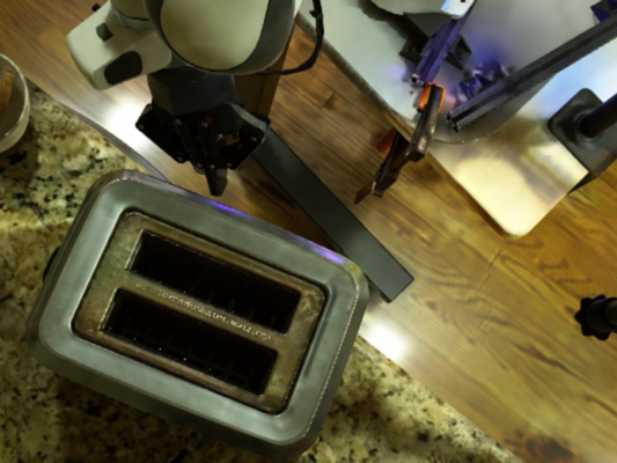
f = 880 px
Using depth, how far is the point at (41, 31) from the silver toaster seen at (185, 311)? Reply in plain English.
Just about 136.1 cm.
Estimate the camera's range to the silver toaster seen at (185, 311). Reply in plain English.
About 74.2 cm from the camera.
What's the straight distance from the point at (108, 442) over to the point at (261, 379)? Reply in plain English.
Approximately 16.6 cm.
